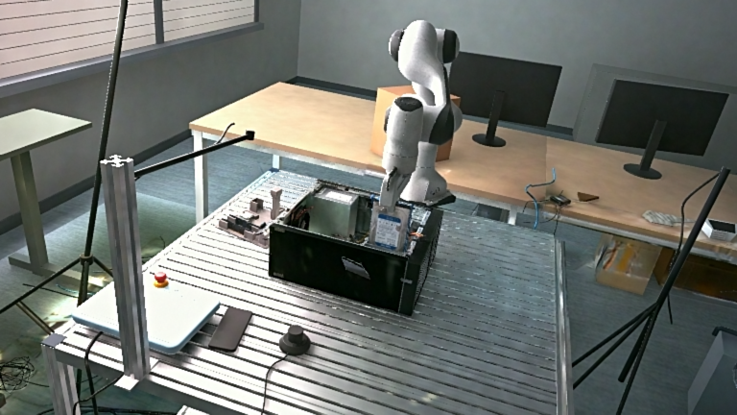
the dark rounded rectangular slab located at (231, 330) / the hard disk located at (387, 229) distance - 48 centimetres
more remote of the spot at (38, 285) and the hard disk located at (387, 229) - The spot at (38, 285)
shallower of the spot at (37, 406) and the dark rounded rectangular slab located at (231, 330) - The dark rounded rectangular slab located at (231, 330)
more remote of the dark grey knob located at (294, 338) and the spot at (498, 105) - The spot at (498, 105)
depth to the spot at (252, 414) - 113 centimetres
